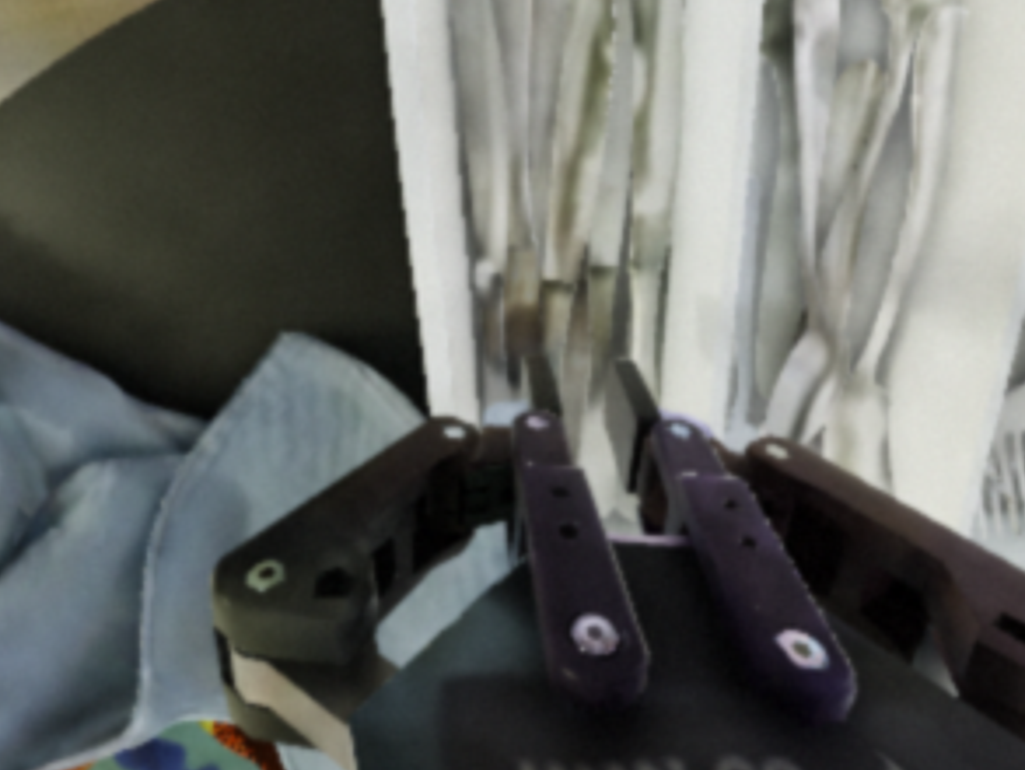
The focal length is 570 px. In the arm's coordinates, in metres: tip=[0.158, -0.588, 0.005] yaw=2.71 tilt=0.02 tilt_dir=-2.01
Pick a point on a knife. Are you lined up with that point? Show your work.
Knife: pixel (564, 236)
Going straight down, the gripper lands at: (560, 332)
Error right in the picture: about -0.002 m
Error up in the picture: about 0.036 m
Picture right, in the arm's axes = (cos(yaw), sin(yaw)) = (cos(2.71), sin(2.71)) = (-0.908, 0.418)
Picture up, in the arm's axes = (-sin(yaw), cos(yaw)) = (-0.418, -0.908)
Move = error right * picture right + error up * picture up = -0.002 * (-0.908, 0.418) + 0.036 * (-0.418, -0.908) = (-0.013, -0.034) m
Goal = tip + move = (0.158, -0.588) + (-0.013, -0.034) = (0.145, -0.622) m
Length of the move = sqrt((-0.013)^2 + (-0.034)^2) = 0.036 m
Lined up (within 0.02 m)? 0.036 >= 0.02, so no
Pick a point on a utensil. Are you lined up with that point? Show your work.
Utensil: pixel (869, 428)
Going straight down, the gripper lands at: (560, 332)
Error right in the picture: about 0.133 m
Error up in the picture: about -0.039 m
Picture right, in the arm's axes = (cos(yaw), sin(yaw)) = (cos(2.71), sin(2.71)) = (-0.908, 0.418)
Picture up, in the arm's axes = (-sin(yaw), cos(yaw)) = (-0.418, -0.908)
Move = error right * picture right + error up * picture up = 0.133 * (-0.908, 0.418) + (-0.039) * (-0.418, -0.908) = (-0.104, 0.091) m
Goal = tip + move = (0.158, -0.588) + (-0.104, 0.091) = (0.054, -0.497) m
Length of the move = sqrt((-0.104)^2 + 0.091^2) = 0.138 m
Lined up (within 0.02 m)? 0.138 >= 0.02, so no
